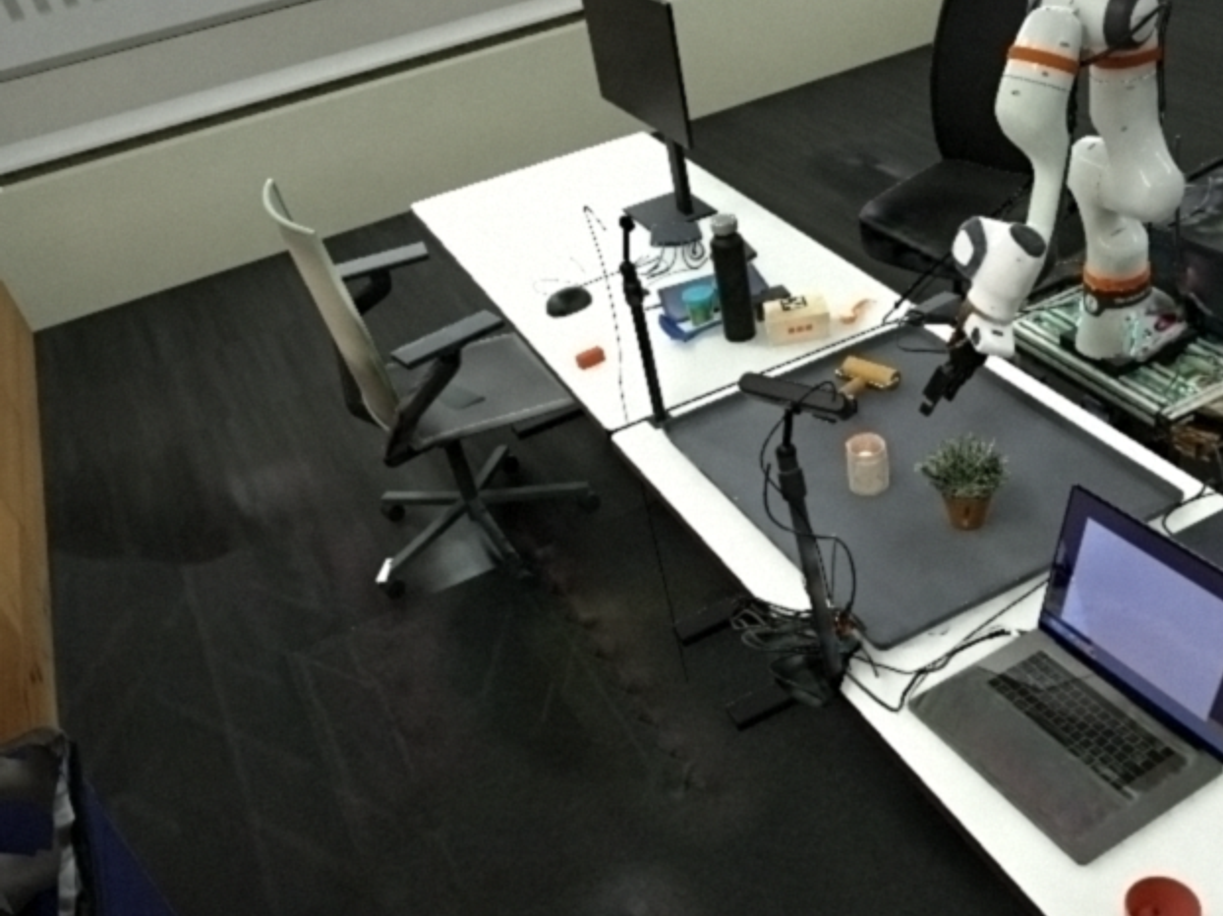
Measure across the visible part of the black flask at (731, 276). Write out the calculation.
True span ≈ 23.4 cm
Edges: (725, 235), (742, 341)
Span in the image = √((742 − 725)² + (341 − 235)²) = 107 px
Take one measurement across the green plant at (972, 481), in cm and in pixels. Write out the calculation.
True span ≈ 13.4 cm
Edges: (945, 440), (990, 507)
Span in the image = √((990 − 945)² + (507 − 440)²) = 81 px
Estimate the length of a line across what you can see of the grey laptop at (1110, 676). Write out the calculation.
True span ≈ 40.2 cm
Edges: (1013, 805), (1203, 556)
Span in the image = √((1203 − 1013)² + (805 − 556)²) = 313 px
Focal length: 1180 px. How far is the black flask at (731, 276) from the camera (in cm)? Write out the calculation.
Depth = focal length × true span / span in the image = 1180 × 23.4 / 107 = 258.1 cm
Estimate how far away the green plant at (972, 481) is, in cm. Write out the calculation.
Depth = focal length × true span / span in the image = 1180 × 13.4 / 81 = 195.2 cm
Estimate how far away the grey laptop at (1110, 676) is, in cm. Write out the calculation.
Depth = focal length × true span / span in the image = 1180 × 40.2 / 313 = 151.6 cm
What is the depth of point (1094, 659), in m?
1.711
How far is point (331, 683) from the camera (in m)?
3.073
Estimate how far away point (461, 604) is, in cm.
324.7
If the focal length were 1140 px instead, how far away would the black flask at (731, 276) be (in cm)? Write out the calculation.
Depth = focal length × true span / span in the image = 1140 × 23.4 / 107 = 249.3 cm
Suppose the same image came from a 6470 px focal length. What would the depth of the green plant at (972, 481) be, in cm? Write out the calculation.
Depth = focal length × true span / span in the image = 6470 × 13.4 / 81 = 1070.3 cm
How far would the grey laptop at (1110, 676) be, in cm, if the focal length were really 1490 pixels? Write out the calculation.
Depth = focal length × true span / span in the image = 1490 × 40.2 / 313 = 191.4 cm
